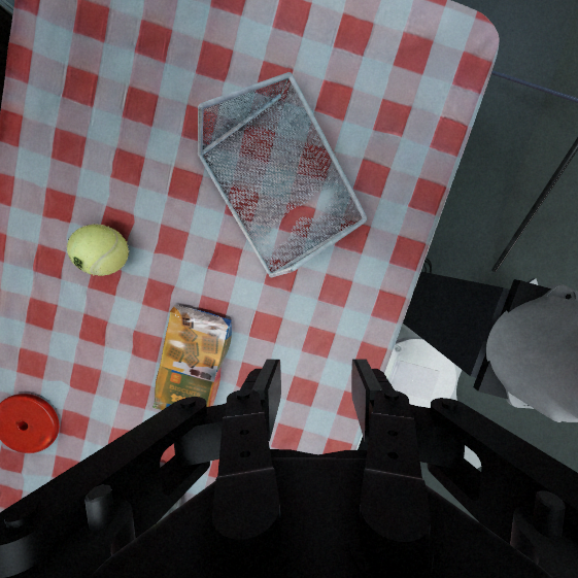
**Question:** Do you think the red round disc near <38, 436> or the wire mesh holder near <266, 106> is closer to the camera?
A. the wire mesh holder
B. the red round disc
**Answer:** A.

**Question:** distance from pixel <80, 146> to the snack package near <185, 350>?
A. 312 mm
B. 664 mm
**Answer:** A.

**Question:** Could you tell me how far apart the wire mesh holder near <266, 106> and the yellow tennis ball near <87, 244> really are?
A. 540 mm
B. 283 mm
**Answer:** B.

